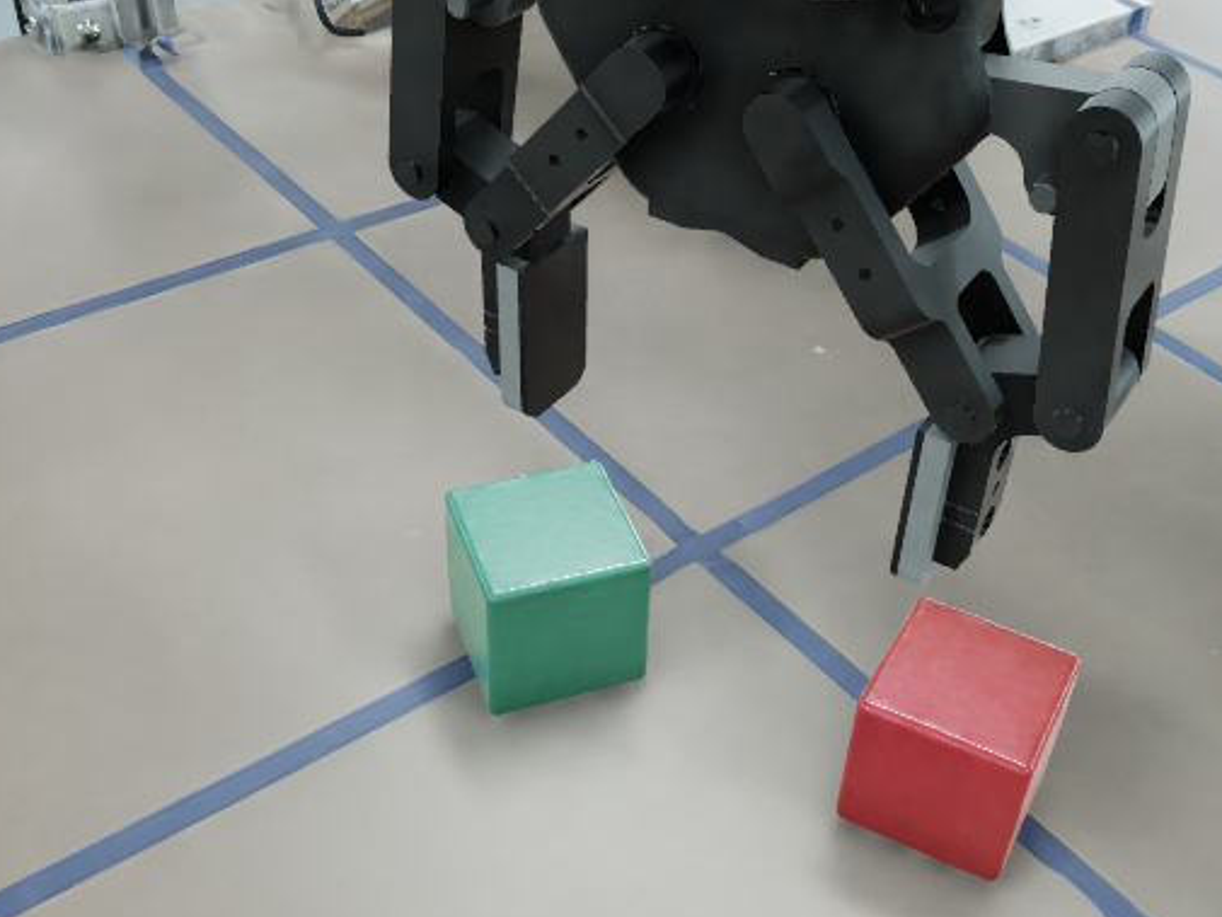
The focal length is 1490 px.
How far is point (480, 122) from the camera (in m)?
0.30
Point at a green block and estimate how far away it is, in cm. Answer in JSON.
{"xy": [572, 586], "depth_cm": 41.8}
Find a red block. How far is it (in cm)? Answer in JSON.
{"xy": [925, 714], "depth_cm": 39.0}
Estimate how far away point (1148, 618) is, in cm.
49.7
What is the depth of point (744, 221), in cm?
25.7
